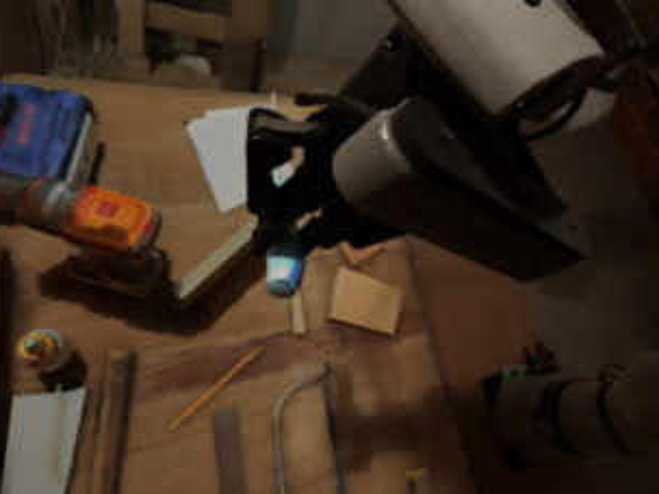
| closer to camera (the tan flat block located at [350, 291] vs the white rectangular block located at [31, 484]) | The white rectangular block |
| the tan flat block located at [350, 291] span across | 132 mm |
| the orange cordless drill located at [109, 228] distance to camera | 388 mm |
